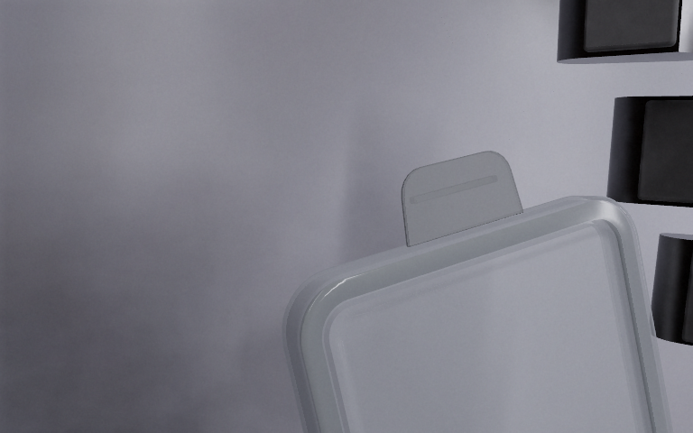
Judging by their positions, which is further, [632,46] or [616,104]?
[616,104]

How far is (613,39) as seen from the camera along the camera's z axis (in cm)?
14.4

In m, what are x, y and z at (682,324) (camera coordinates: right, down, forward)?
(0.091, 0.029, 0.166)

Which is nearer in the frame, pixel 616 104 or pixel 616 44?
pixel 616 44

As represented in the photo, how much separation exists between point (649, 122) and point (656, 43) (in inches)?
1.03

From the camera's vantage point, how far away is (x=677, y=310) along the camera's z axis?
0.166 metres

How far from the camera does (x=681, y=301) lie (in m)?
0.165

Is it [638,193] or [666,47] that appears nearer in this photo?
[666,47]

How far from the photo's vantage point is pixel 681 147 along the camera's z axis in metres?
0.156

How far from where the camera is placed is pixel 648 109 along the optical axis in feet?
0.521

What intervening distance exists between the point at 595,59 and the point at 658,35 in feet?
0.055

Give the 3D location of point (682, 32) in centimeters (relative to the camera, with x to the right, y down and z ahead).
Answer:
(7.6, -4.2, 13.8)

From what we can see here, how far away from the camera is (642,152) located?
0.527 feet

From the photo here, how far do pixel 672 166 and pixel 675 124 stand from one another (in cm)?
1.1

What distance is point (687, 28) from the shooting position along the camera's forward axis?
0.139 m

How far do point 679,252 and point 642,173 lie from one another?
0.081 feet

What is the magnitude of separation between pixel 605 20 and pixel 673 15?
1.4cm

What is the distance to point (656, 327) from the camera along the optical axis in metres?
0.171

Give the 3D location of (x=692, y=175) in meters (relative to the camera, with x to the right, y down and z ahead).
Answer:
(0.088, -0.010, 0.155)

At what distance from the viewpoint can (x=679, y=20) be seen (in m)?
0.138
